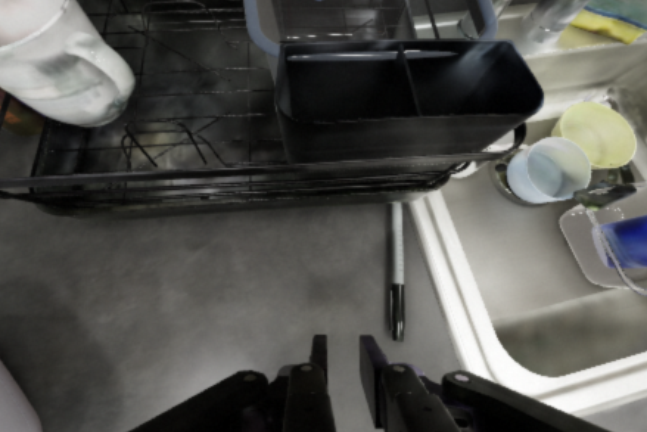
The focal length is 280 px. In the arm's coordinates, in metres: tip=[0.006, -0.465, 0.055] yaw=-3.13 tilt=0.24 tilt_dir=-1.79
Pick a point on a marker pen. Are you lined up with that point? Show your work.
Marker pen: pixel (398, 264)
Where the gripper would land: (325, 334)
Offset right in the picture ≈ 0.070 m
Offset up in the picture ≈ 0.062 m
Picture right, in the arm's axes = (cos(yaw), sin(yaw)) = (cos(-3.13), sin(-3.13)) = (-1.000, -0.012)
Picture up, in the arm's axes = (-sin(yaw), cos(yaw)) = (0.012, -1.000)
Move = offset right * picture right + offset up * picture up = 0.070 * (-1.000, -0.012) + 0.062 * (0.012, -1.000) = (-0.069, -0.063) m
Goal = tip + move = (0.006, -0.465) + (-0.069, -0.063) = (-0.063, -0.528) m
Distance to move = sqrt((-0.069)^2 + (-0.063)^2) = 0.093 m
Lined up (within 0.02 m)? 0.093 >= 0.02, so no
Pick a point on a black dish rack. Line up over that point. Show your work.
Black dish rack: pixel (199, 173)
Where the gripper would land: (325, 334)
Offset right in the picture ≈ -0.084 m
Offset up in the picture ≈ 0.099 m
Picture right, in the arm's axes = (cos(yaw), sin(yaw)) = (cos(-3.13), sin(-3.13)) = (-1.000, -0.012)
Picture up, in the arm's axes = (-sin(yaw), cos(yaw)) = (0.012, -1.000)
Move = offset right * picture right + offset up * picture up = -0.084 * (-1.000, -0.012) + 0.099 * (0.012, -1.000) = (0.085, -0.098) m
Goal = tip + move = (0.006, -0.465) + (0.085, -0.098) = (0.091, -0.563) m
Distance to move = sqrt(0.085^2 + (-0.098)^2) = 0.130 m
Lined up before the move (within 0.02 m)? 0.130 >= 0.02, so no
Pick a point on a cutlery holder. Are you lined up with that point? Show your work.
Cutlery holder: pixel (406, 93)
Where the gripper would land: (325, 334)
Offset right in the picture ≈ 0.037 m
Offset up in the picture ≈ 0.140 m
Picture right, in the arm's axes = (cos(yaw), sin(yaw)) = (cos(-3.13), sin(-3.13)) = (-1.000, -0.012)
Picture up, in the arm's axes = (-sin(yaw), cos(yaw)) = (0.012, -1.000)
Move = offset right * picture right + offset up * picture up = 0.037 * (-1.000, -0.012) + 0.140 * (0.012, -1.000) = (-0.035, -0.140) m
Goal = tip + move = (0.006, -0.465) + (-0.035, -0.140) = (-0.029, -0.605) m
Distance to move = sqrt((-0.035)^2 + (-0.140)^2) = 0.144 m
Lined up (within 0.02 m)? 0.144 >= 0.02, so no
